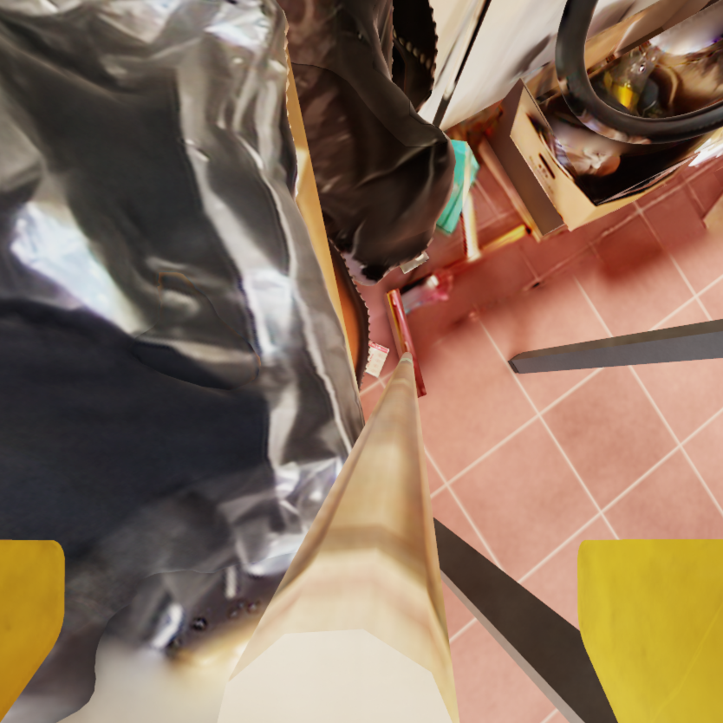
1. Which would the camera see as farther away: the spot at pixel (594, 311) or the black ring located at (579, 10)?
The spot at pixel (594, 311)
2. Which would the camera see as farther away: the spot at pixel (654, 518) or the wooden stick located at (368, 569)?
The spot at pixel (654, 518)
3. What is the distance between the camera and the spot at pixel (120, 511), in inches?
7.7 inches
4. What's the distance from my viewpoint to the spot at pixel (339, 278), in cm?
51.8 centimetres
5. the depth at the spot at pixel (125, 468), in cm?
19.1 centimetres
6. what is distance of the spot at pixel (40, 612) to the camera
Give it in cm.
7.8 centimetres
